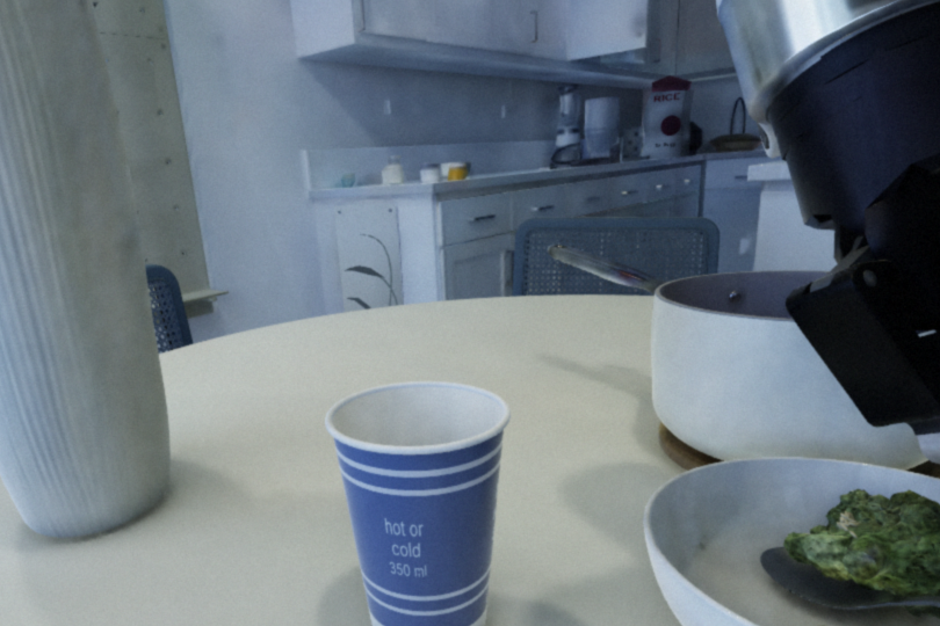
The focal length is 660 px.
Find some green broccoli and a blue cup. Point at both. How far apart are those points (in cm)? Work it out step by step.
Green broccoli: at (899, 526), depth ≈ 28.8 cm
Blue cup: at (414, 459), depth ≈ 26.8 cm
Difference across the image ≈ 21.6 cm
Depth difference = 28.8 - 26.8 = 2.0 cm
Distance = √(difference across the image² + depth difference²) = √(21.6² + 2.0²) = 21.7 cm
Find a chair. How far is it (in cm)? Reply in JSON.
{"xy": [535, 224], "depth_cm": 157.5}
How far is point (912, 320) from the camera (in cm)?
24.1
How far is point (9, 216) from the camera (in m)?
0.349
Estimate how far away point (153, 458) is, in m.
0.462
